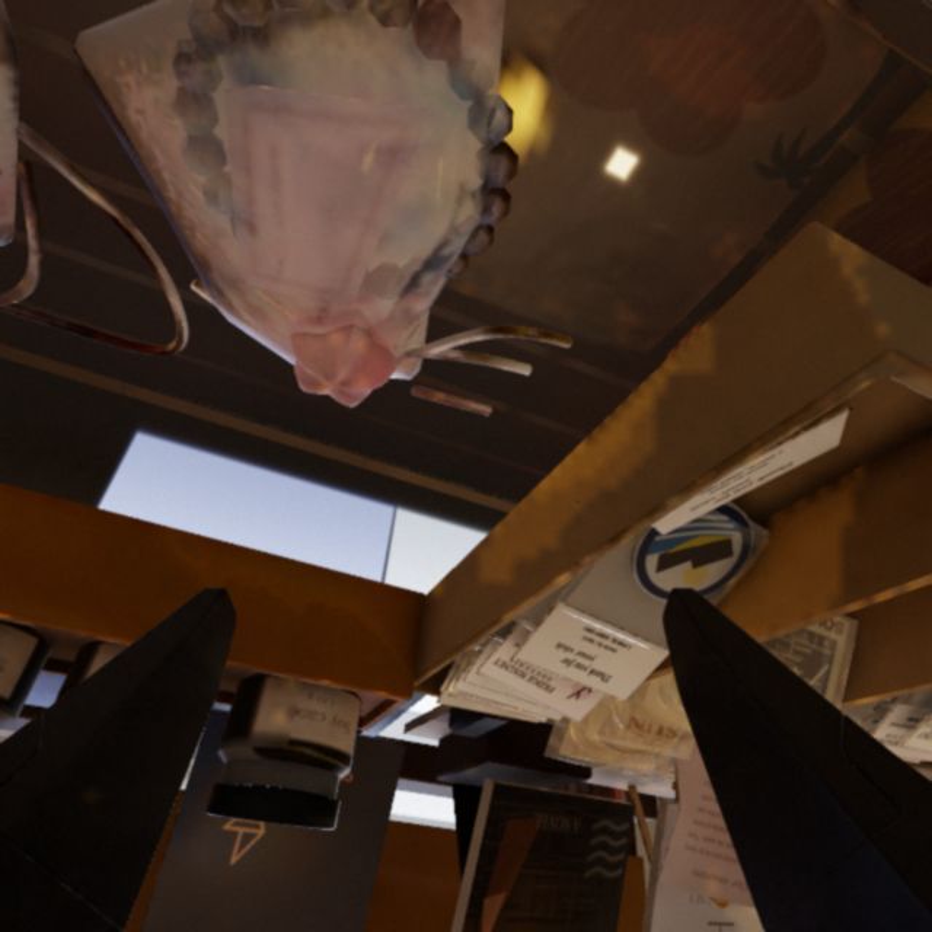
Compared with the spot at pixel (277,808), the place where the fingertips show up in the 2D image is higher.
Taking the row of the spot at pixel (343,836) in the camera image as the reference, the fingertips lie above it.
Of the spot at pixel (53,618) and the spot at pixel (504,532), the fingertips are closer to the spot at pixel (504,532).
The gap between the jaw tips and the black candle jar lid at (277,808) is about 19.4 cm.
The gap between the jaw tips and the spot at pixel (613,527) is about 7.3 cm.
